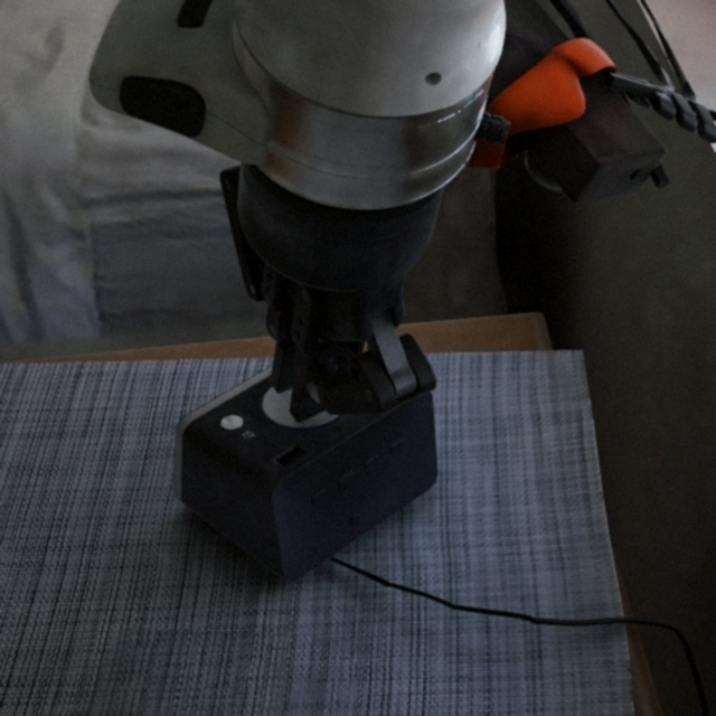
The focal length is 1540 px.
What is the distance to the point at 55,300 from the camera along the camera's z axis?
48.50 inches

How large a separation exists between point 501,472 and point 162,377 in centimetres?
20.0

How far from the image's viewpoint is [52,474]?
2.557 feet

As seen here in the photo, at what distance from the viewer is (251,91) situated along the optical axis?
0.490 meters

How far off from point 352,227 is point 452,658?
0.222m

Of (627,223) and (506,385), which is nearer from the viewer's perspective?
(506,385)

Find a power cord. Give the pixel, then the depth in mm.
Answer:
(530, 620), 655 mm

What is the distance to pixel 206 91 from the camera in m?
0.498

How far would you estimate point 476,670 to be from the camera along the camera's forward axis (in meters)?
0.655

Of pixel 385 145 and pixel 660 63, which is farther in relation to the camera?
pixel 660 63

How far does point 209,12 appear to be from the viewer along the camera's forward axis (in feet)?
1.682

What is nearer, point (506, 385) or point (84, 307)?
point (506, 385)

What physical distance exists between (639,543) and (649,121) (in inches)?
12.63

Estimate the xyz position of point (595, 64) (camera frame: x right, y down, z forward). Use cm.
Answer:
(8.6, -10.6, 55.5)

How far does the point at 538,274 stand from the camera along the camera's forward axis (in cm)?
153.4

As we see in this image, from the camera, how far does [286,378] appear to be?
26.72 inches

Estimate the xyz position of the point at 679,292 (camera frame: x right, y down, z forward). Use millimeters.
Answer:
(186, -38, 893)

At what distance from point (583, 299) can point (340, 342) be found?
2.166 ft
